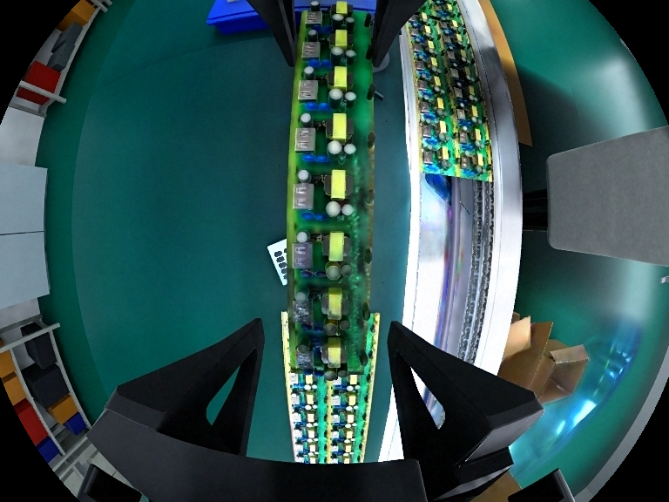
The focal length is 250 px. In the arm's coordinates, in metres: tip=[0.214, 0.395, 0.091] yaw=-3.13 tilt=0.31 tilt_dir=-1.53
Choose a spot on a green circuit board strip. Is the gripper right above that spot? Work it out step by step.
Green circuit board strip: at (327, 246)
Where the gripper would land: (326, 313)
Offset right in the image ≈ 0.000 m
Offset up in the image ≈ 0.039 m
Image right, in the arm's axes = (cos(yaw), sin(yaw)) = (cos(-3.13), sin(-3.13)) = (-1.000, -0.012)
Image up, in the arm's axes = (-sin(yaw), cos(yaw)) = (0.012, -1.000)
Move = offset right * image right + offset up * image up = 0.000 * (-1.000, -0.012) + 0.039 * (0.012, -1.000) = (0.000, -0.039) m
New position = tip + move = (0.214, 0.395) + (0.000, -0.039) = (0.214, 0.356) m
Length of the move = sqrt(0.000^2 + (-0.039)^2) = 0.039 m
Lined up (within 0.02 m)? 0.039 >= 0.02, so no
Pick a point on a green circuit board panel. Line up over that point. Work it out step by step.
Green circuit board panel: at (436, 88)
Where the gripper would land: (326, 313)
Offset right in the image ≈ 0.116 m
Offset up in the image ≈ 0.212 m
Image right, in the arm's axes = (cos(yaw), sin(yaw)) = (cos(-3.13), sin(-3.13)) = (-1.000, -0.012)
Image up, in the arm's axes = (-sin(yaw), cos(yaw)) = (0.012, -1.000)
Move = offset right * image right + offset up * image up = 0.116 * (-1.000, -0.012) + 0.212 * (0.012, -1.000) = (-0.113, -0.213) m
New position = tip + move = (0.214, 0.395) + (-0.113, -0.213) = (0.101, 0.182) m
Length of the move = sqrt((-0.113)^2 + (-0.213)^2) = 0.241 m
Lined up already (within 0.02 m)? 0.241 >= 0.02, so no
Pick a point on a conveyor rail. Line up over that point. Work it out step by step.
Conveyor rail: at (491, 345)
Where the gripper would land: (326, 313)
Offset right in the image ≈ 0.214 m
Offset up in the image ≈ -0.094 m
Image right, in the arm's axes = (cos(yaw), sin(yaw)) = (cos(-3.13), sin(-3.13)) = (-1.000, -0.012)
Image up, in the arm's axes = (-sin(yaw), cos(yaw)) = (0.012, -1.000)
Move = offset right * image right + offset up * image up = 0.214 * (-1.000, -0.012) + (-0.094) * (0.012, -1.000) = (-0.215, 0.091) m
New position = tip + move = (0.214, 0.395) + (-0.215, 0.091) = (-0.001, 0.486) m
Length of the move = sqrt((-0.215)^2 + 0.091^2) = 0.233 m
Lined up already (within 0.02 m)? 0.233 >= 0.02, so no
